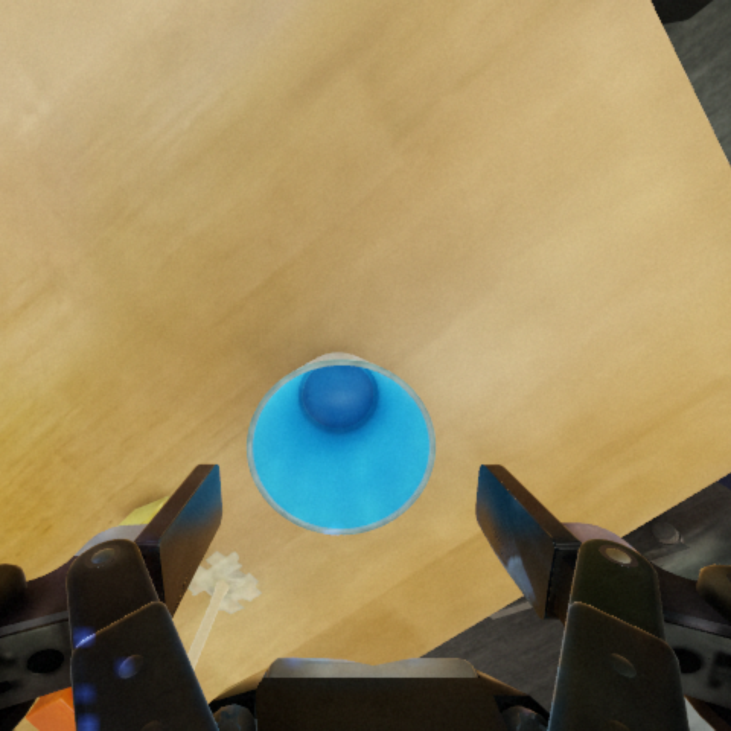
Q1. L/R offset to the stick @ x=194, y=658 from the tips?
A1. Just about 3.5 inches to the left.

Q2. Compute the lateral displacement of the surface at x=474, y=113 from the center of the fingertips.
A2. Just about 2.9 inches to the right.

Q3. In the wrist camera image, what side-to-side and up-down translation aligns the tool tip with the surface at x=121, y=472?
A3. 6.0 inches to the left and 2.2 inches down, roughly.

Q4. how far do the fingers have to go forward to get to the stick @ x=194, y=658
A4. Still 1.9 inches.

Q5. how far ahead along the gripper direction is the blue cup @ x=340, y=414
A5. Approximately 3.7 inches.

Q6. In the direction the fingers point, how far is the surface at x=121, y=472 ahead of the jaws?
A6. Estimated 3.8 inches.

